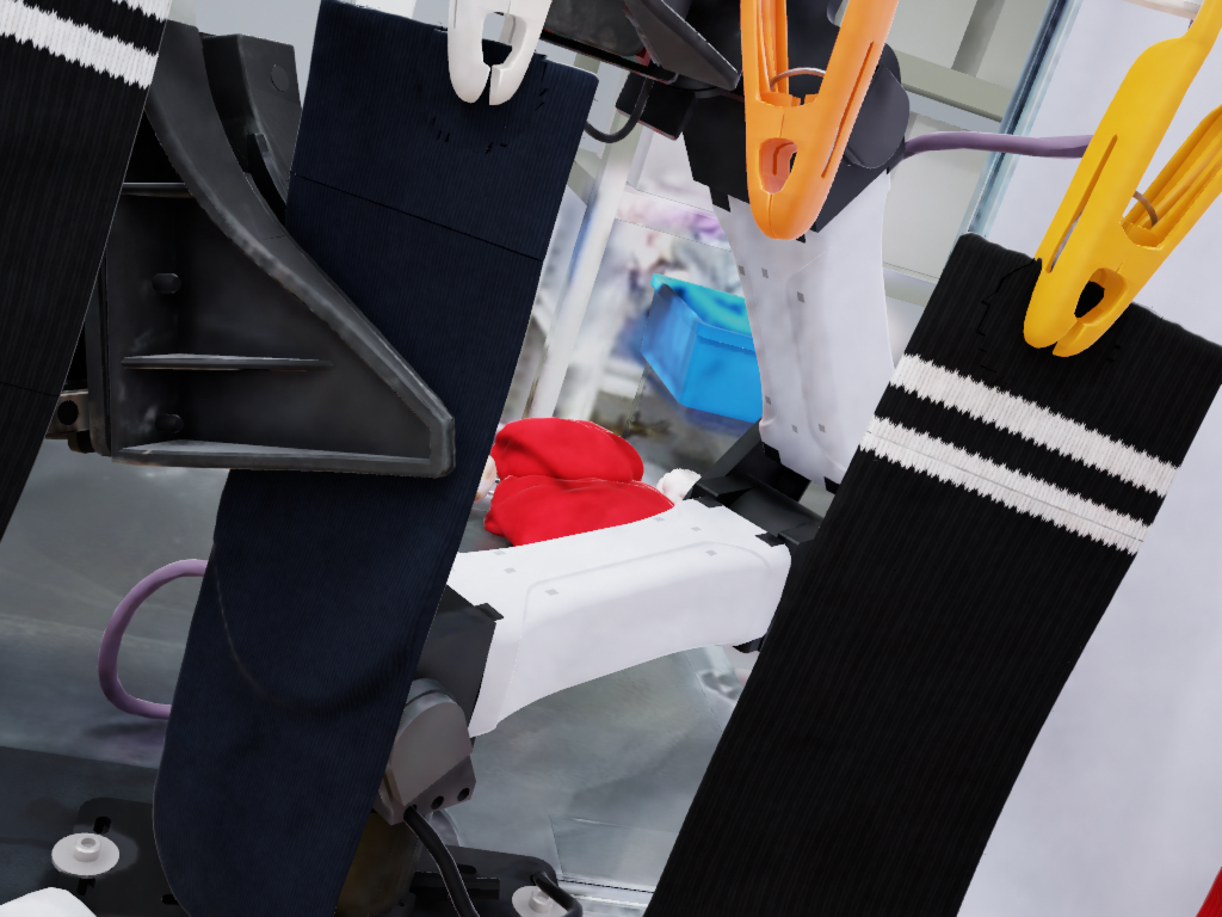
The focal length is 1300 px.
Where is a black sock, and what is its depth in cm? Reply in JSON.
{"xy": [1028, 441], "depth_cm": 26.3}
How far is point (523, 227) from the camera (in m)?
0.274
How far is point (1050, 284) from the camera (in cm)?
25.2
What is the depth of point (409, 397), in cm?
28.4
